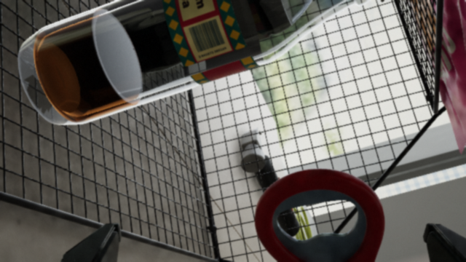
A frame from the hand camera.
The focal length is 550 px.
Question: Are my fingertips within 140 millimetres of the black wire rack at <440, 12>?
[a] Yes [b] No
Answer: [b] No

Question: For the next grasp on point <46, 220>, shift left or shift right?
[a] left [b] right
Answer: [a] left

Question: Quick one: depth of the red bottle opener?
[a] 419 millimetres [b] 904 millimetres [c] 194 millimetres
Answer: [c] 194 millimetres

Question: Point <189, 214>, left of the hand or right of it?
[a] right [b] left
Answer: [b] left

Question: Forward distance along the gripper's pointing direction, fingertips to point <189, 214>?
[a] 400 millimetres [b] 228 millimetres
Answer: [b] 228 millimetres

